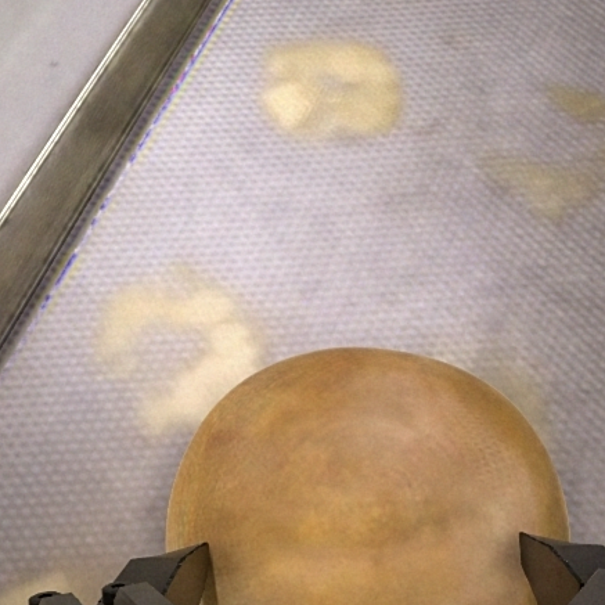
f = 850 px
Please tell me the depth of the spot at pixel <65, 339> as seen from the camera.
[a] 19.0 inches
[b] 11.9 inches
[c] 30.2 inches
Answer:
b
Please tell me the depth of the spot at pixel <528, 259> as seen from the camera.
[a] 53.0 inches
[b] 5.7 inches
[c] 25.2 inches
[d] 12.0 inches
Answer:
d
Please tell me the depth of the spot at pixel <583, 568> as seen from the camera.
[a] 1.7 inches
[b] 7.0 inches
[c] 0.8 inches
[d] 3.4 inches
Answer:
b
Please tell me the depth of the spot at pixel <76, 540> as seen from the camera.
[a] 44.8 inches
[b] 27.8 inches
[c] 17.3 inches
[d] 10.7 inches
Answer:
d
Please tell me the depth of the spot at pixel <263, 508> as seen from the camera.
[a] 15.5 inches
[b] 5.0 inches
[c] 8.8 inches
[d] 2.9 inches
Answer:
c
